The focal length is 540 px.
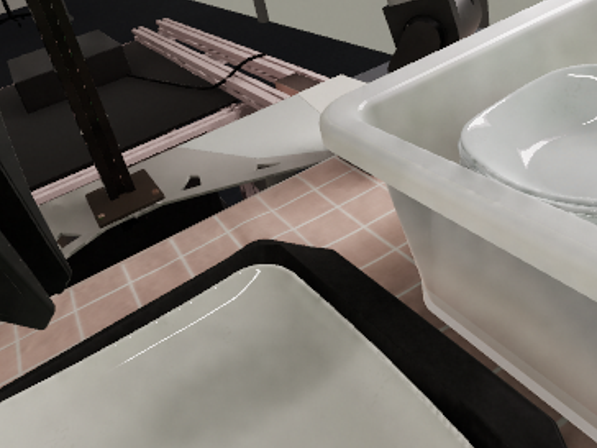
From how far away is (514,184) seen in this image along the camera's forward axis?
284 millimetres

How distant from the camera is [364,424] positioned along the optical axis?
12.59 inches

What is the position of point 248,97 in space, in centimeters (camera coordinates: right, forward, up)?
(-8.8, 86.0, 21.6)

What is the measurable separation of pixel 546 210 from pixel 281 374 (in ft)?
0.653

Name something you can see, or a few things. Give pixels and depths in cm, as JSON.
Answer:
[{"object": "dish", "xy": [579, 143], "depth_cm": 33.5}]

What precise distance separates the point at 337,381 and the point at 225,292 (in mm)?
102

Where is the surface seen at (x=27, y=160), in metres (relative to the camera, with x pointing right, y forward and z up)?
(-0.451, 0.851, 0.113)

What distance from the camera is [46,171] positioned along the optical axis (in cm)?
79.9

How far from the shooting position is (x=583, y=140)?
0.336 m

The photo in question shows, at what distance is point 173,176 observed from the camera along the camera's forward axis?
62.4cm

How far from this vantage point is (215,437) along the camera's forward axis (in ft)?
1.083

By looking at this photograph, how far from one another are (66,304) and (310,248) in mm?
218

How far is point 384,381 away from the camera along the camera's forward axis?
32.8 cm

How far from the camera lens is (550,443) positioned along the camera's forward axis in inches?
10.92

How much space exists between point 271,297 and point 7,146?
9.52 inches
